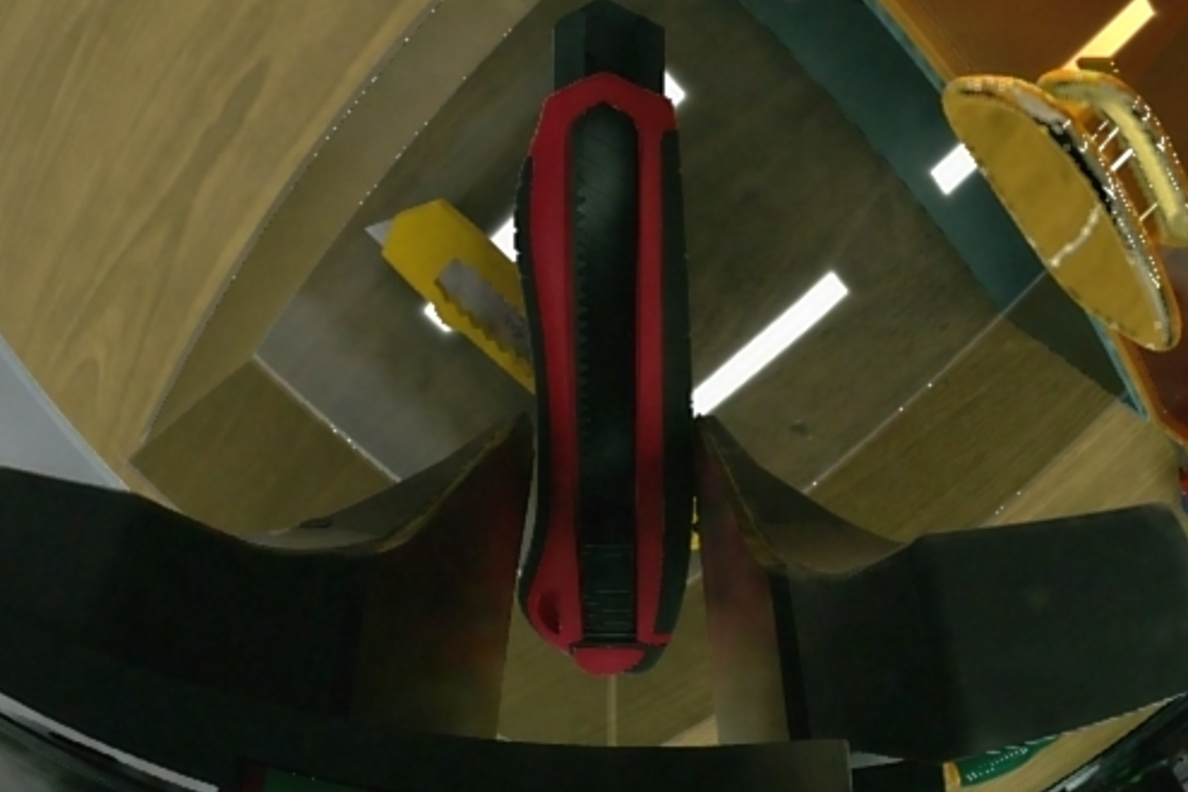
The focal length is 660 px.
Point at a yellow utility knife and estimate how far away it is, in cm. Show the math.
Position in the image: (488, 274)
Opposite edges: (439, 321), (506, 254)
Size in the image = √((506 − 439)² + (321 − 254)²) = 95 px
Real size ≈ 2.5 cm
Distance = focal length × real size / size in the image = 660 × 2.5 / 95 = 17.4 cm
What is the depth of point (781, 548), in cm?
7.0
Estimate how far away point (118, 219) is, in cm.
17.1
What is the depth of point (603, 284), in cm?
13.0
